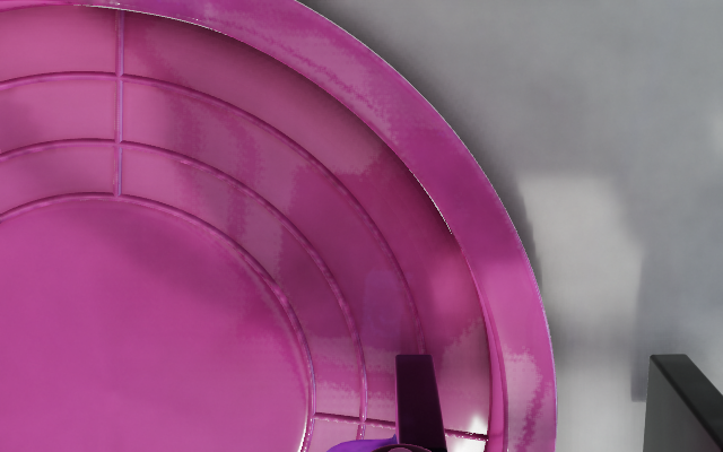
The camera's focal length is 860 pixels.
The actual distance between the spot at (x=48, y=183) and the spot at (x=234, y=255) is close to 0.038 m.
The depth at the spot at (x=699, y=218) is 0.166 m.
The spot at (x=572, y=71) is at a depth of 0.160 m.
The spot at (x=128, y=293) sits 0.171 m from the camera.
The 3D distance between the spot at (x=332, y=197) and the spot at (x=699, y=218) comes to 0.071 m.
